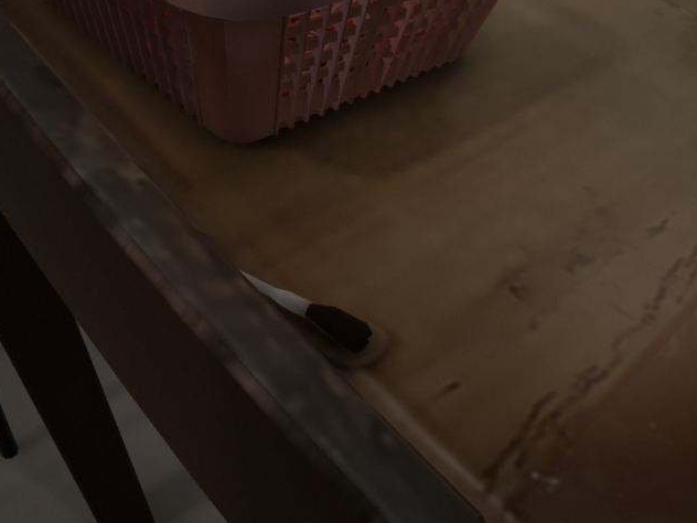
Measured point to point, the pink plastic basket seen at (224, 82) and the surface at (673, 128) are 167 millimetres apart.
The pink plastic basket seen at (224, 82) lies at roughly 201 millimetres from the camera.
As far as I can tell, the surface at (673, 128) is 264 millimetres from the camera.
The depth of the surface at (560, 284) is 199 millimetres.
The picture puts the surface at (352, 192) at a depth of 216 millimetres.
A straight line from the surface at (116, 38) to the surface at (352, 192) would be 103 millimetres long.
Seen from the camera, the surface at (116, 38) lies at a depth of 246 millimetres.
